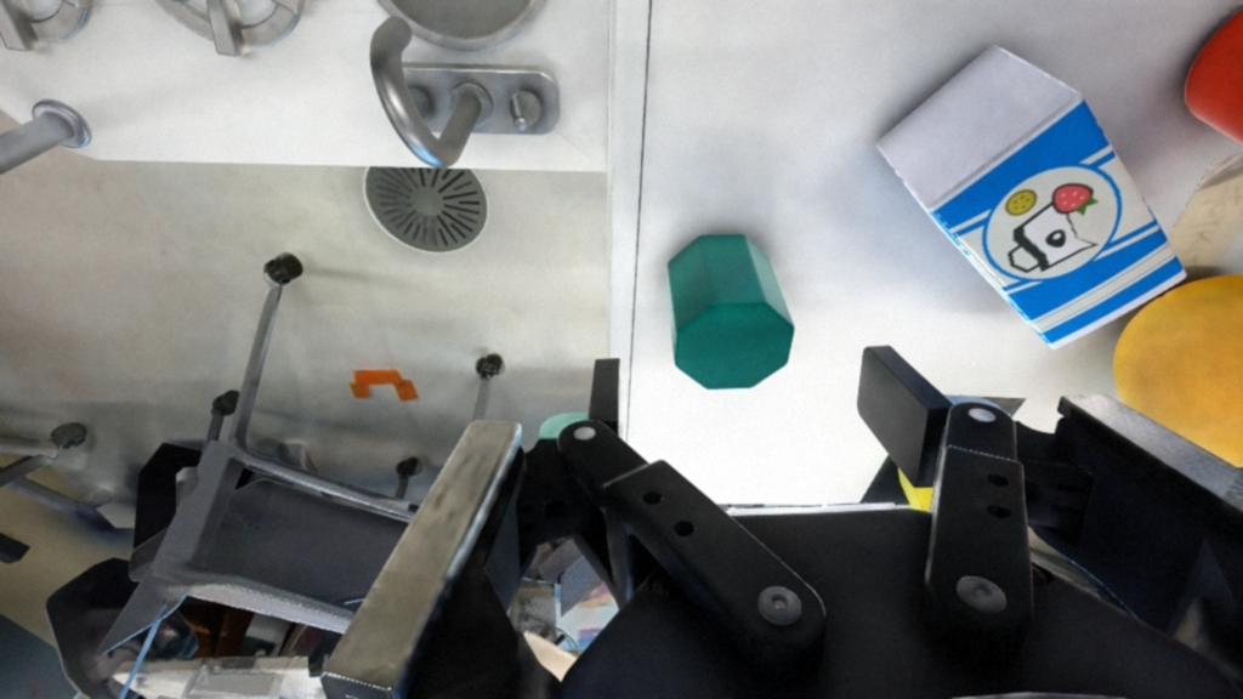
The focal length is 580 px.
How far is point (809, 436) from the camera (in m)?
0.278
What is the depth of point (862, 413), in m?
0.165
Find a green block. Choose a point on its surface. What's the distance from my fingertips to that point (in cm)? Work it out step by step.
Where the fingertips would meet: pixel (736, 366), depth ~ 17.2 cm
Green block: pixel (725, 284), depth ~ 17.8 cm
Ahead = object depth - fingertip depth = 17.8 - 17.2 = 0.6 cm
Right of the fingertips ~ -0.2 cm
Down from the fingertips ~ -2.5 cm
Total distance = sqrt(ahead**2 + right**2 + down**2) = sqrt(0.6**2 + (-0.2)**2 + (-2.5)**2) = 2.6 cm
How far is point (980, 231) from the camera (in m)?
0.154
